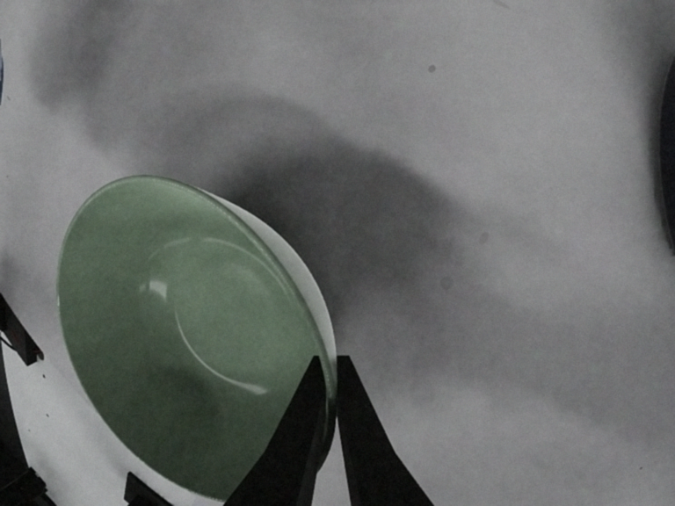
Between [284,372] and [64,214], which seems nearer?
[284,372]

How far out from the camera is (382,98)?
138 millimetres

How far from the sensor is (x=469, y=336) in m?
0.149

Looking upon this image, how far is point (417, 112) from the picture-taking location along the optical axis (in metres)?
0.136

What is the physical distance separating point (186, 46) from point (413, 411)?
0.229 m

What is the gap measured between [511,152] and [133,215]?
0.523ft

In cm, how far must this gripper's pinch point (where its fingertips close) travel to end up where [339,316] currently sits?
5.4

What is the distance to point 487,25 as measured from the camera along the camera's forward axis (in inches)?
4.70

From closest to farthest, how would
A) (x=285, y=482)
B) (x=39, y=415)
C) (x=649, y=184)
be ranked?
(x=285, y=482), (x=649, y=184), (x=39, y=415)

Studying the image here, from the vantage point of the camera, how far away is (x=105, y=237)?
0.126 meters

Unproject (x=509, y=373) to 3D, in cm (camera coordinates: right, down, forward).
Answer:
(8.4, 5.9, 14.8)

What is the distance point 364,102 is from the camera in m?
0.140

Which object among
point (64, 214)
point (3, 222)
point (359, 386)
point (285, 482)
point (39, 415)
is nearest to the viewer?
point (285, 482)

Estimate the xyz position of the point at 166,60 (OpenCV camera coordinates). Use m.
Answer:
(-0.096, -0.108, 0.158)

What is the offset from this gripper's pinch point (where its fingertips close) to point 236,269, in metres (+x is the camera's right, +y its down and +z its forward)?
(-0.043, -0.029, 0.042)

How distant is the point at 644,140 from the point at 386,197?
0.424ft

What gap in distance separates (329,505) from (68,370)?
25.9 cm

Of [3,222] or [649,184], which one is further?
[3,222]

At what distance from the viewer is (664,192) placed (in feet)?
0.341

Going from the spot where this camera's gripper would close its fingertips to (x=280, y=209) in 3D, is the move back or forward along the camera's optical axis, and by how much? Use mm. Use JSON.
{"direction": "forward", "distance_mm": 50}

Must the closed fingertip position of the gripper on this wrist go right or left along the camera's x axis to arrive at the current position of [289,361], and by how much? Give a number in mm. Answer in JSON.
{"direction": "left", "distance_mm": 20}

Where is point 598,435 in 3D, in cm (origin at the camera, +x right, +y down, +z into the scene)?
(15.1, 10.5, 14.1)

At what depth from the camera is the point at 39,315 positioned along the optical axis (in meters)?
0.240

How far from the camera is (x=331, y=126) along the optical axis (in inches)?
5.73

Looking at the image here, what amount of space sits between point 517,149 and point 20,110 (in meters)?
0.379

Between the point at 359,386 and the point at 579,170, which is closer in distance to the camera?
the point at 359,386

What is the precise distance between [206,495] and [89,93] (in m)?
0.248
